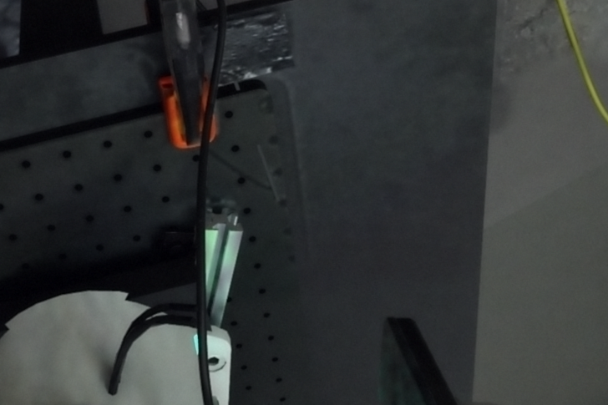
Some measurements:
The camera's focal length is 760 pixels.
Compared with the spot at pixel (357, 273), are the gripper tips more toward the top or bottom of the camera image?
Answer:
bottom
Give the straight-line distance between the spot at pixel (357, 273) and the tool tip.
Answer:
42.1 centimeters
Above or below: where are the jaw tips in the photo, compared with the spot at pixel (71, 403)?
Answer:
above
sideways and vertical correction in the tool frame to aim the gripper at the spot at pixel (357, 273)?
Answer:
12.0 centimeters to the right; 17.4 centimeters down
